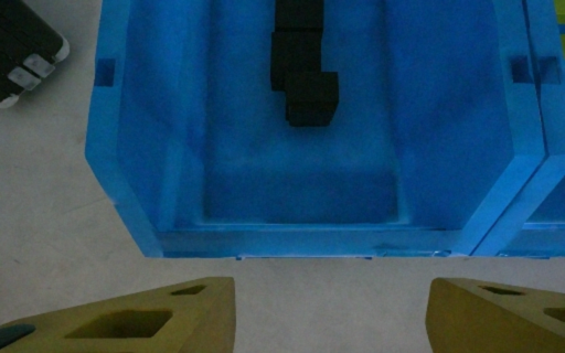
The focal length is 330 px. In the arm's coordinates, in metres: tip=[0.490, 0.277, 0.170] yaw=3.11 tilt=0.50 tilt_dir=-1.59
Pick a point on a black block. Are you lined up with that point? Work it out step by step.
Black block: at (320, 87)
Going straight down, the gripper lands at: (300, 261)
Offset right in the picture ≈ 0.012 m
Offset up in the picture ≈ 0.102 m
Picture right, in the arm's axes = (cos(yaw), sin(yaw)) = (cos(3.11), sin(3.11)) = (-1.000, 0.032)
Picture up, in the arm's axes = (-sin(yaw), cos(yaw)) = (-0.032, -1.000)
Move = offset right * picture right + offset up * picture up = 0.012 * (-1.000, 0.032) + 0.102 * (-0.032, -1.000) = (-0.015, -0.102) m
Target = tip + move = (0.490, 0.277) + (-0.015, -0.102) = (0.475, 0.175) m
Length of the move = sqrt((-0.015)^2 + (-0.102)^2) = 0.103 m
Lined up (within 0.02 m)? 0.103 >= 0.02, so no
